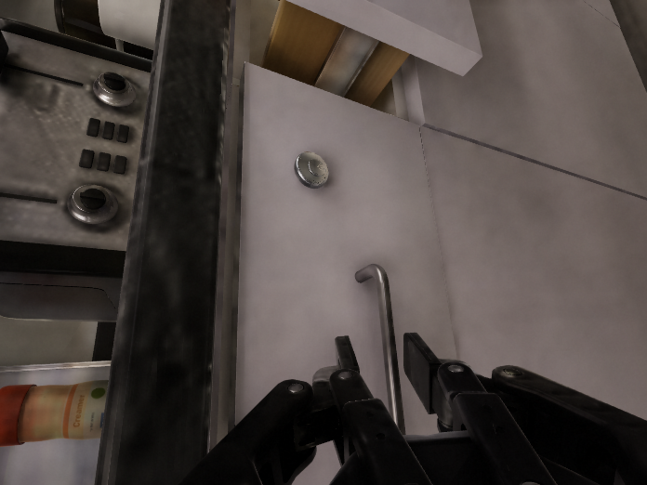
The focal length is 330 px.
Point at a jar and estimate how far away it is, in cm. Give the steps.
Position in the image: (15, 403)
Opposite edges: (44, 385), (47, 440)
Size in pixels = √((47 - 44)² + (440 - 385)²) = 55 px
Physical size ≈ 7.0 cm
Depth = focal length · physical size / size in pixels = 330 · 7.0 / 55 = 42.0 cm
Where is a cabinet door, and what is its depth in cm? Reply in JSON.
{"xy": [607, 11], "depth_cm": 63.8}
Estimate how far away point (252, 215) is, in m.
0.20
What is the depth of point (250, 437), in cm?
9.2
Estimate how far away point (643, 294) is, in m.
0.38
